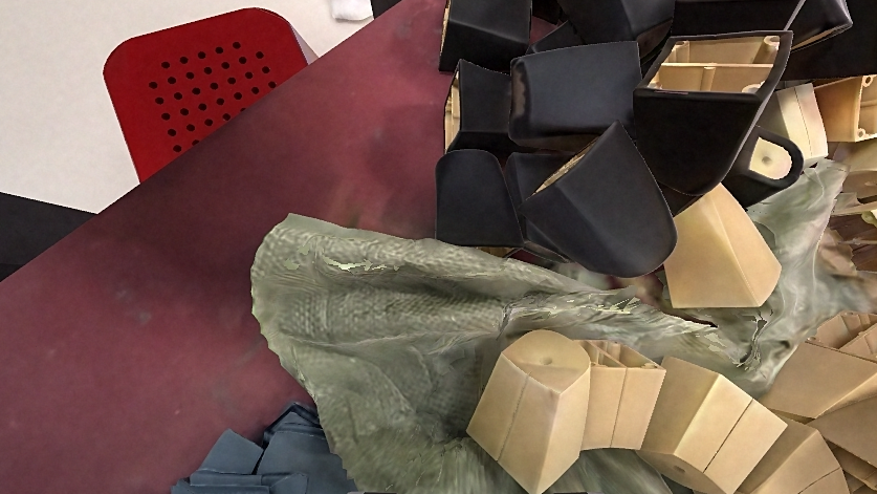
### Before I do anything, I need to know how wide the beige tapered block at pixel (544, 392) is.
I'd put it at 6.5 centimeters.

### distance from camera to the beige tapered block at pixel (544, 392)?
Maybe 18.2 centimeters.

